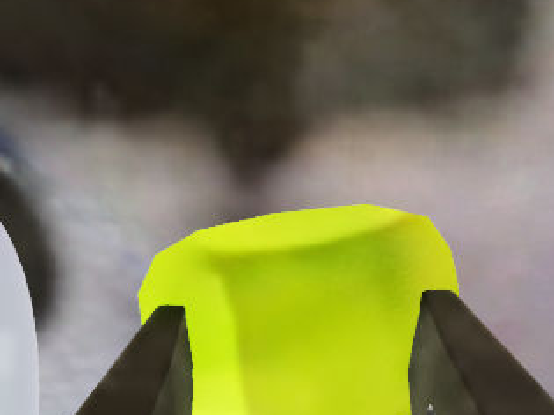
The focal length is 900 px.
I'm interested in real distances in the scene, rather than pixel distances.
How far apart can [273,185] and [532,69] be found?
5.4cm

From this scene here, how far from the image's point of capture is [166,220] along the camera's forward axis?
7.40 inches

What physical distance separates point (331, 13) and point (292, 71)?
14mm

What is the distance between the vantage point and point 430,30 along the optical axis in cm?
15.3

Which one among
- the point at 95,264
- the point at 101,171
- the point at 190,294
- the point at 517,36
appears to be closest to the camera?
the point at 190,294

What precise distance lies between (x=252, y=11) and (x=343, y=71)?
0.020m

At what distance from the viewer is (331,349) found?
107mm

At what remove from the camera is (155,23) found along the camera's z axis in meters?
0.152

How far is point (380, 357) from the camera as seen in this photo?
109 mm

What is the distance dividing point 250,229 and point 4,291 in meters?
0.082

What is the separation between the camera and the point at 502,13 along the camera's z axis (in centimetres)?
15.0

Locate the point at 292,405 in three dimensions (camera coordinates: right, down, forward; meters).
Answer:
(0.002, 0.025, 0.117)

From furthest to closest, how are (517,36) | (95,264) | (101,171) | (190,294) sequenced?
(95,264), (101,171), (517,36), (190,294)

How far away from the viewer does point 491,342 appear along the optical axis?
87mm

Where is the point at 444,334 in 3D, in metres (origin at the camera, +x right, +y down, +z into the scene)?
(0.016, 0.012, 0.089)

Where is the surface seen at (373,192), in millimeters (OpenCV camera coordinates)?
(19, -3, 181)

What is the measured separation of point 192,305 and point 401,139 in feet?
0.259

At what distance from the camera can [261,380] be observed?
4.46 inches

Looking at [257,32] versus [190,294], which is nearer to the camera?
[190,294]

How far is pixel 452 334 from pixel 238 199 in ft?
0.323

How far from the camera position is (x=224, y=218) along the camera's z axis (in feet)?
0.614

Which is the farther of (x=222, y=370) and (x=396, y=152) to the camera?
(x=396, y=152)

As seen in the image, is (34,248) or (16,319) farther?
(34,248)
